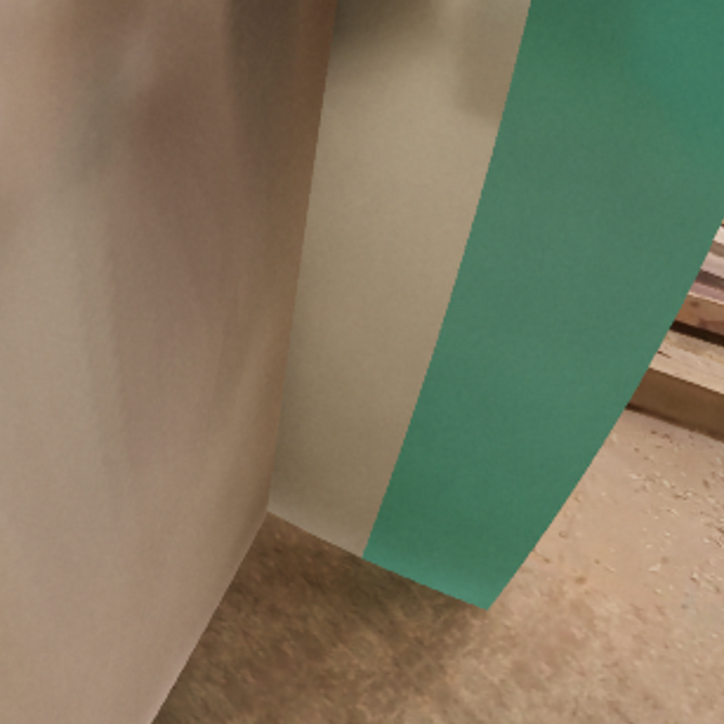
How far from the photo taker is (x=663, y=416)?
1282 mm

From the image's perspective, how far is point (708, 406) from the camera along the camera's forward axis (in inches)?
48.44

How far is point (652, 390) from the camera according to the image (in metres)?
1.251

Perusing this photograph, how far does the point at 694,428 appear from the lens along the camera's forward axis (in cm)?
127.5

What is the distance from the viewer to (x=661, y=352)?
1.261 meters

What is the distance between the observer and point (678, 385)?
1223mm

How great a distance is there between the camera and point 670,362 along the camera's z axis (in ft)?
4.082

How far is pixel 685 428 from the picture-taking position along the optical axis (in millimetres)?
1283

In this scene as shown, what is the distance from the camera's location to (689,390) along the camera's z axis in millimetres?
1221
